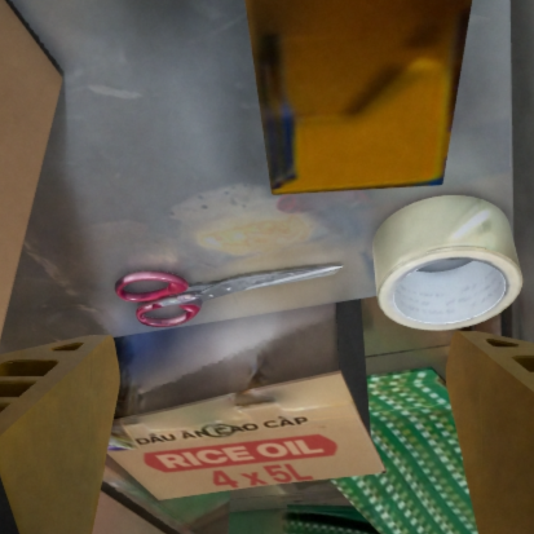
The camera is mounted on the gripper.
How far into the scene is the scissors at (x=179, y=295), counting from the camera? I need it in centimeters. 54.5 centimeters
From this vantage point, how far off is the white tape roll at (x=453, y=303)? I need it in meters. 0.499 meters
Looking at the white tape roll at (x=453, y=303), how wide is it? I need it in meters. 0.093 meters
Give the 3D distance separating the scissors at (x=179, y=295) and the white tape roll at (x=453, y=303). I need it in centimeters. 21.7 centimeters
